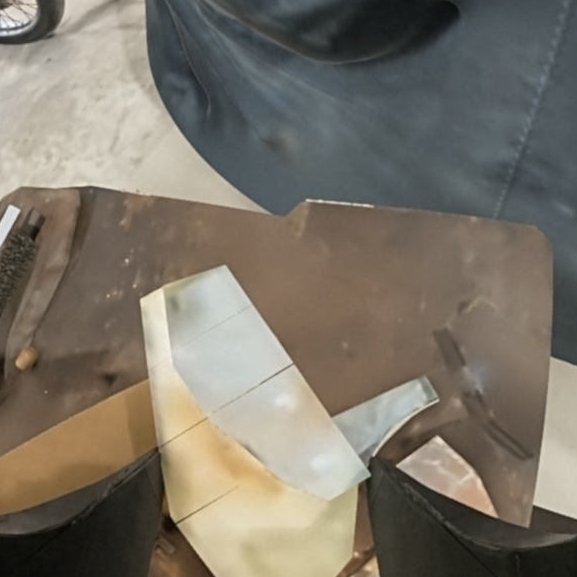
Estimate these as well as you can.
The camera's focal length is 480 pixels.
Input: Order point (210, 335) and point (52, 448) by distance to the camera: which is closest?
Output: point (210, 335)
Input: How far away does point (573, 295) sit from the point where this was shot? Measure in inches. Roughly is fine.
Output: 21
Input: What's the depth to point (494, 549)? Measure in inches. Roughly is fine.
Output: 2
Input: At what distance from the camera does point (401, 74) appear? Measure in inches. Roughly is fine.
Output: 16
Input: Of the two, point (259, 165) and point (117, 572), which is closest to the camera?
Output: point (117, 572)
